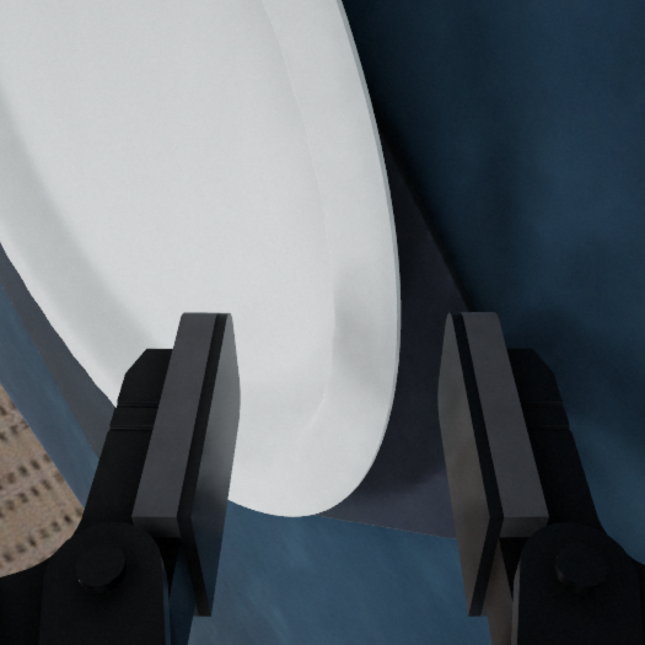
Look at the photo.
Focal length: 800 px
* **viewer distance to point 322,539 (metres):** 0.228
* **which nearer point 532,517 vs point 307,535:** point 532,517
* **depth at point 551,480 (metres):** 0.097
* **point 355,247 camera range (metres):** 0.113
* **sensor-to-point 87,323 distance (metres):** 0.251
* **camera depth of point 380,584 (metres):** 0.211
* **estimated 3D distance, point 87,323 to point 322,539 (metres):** 0.098
